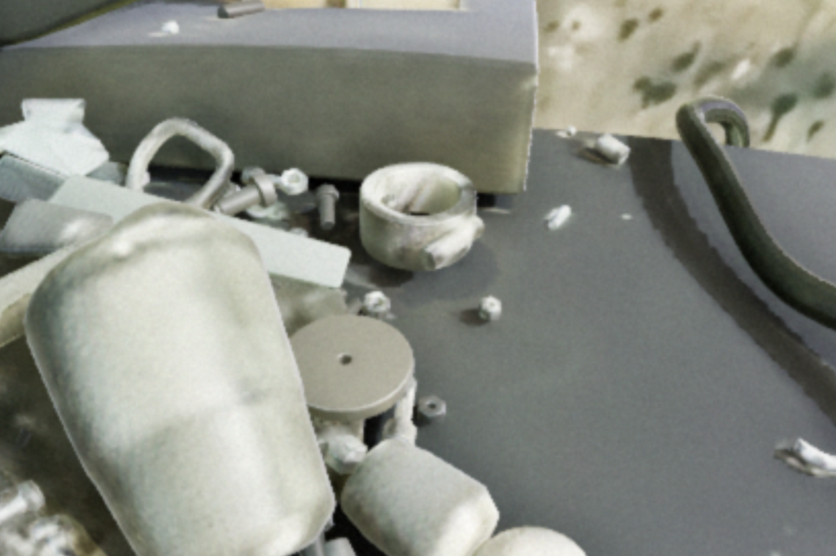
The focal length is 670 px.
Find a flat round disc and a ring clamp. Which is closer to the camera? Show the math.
Flat round disc: at (346, 360), depth ≈ 10.8 cm
Ring clamp: at (444, 224), depth ≈ 13.9 cm
Comparison: 10.8 < 13.9
Closer: flat round disc
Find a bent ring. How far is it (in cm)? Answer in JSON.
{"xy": [175, 128], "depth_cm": 13.8}
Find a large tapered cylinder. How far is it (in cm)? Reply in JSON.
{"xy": [202, 493], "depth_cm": 6.5}
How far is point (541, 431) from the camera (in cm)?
11.3
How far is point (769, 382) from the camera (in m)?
0.124
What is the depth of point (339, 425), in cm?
10.2
